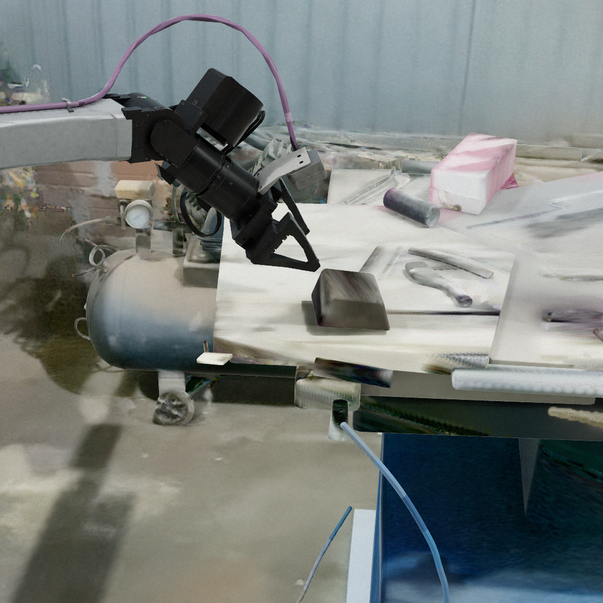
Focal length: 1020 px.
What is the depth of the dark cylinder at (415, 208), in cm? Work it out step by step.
Real size ≈ 9.6 cm
Edge pixels: (384, 194), (439, 219)
Size in the image = √((439 − 384)² + (219 − 194)²) = 60 px
Distance = focal length × real size / size in the image = 1020 × 9.6 / 60 = 163.2 cm
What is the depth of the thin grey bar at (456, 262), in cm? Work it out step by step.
Real size ≈ 12.8 cm
Edge pixels: (409, 247), (492, 274)
Size in the image = √((492 − 409)² + (274 − 247)²) = 87 px
Distance = focal length × real size / size in the image = 1020 × 12.8 / 87 = 150.1 cm
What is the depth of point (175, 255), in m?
2.512
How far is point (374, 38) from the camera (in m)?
2.615
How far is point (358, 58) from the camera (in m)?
2.642
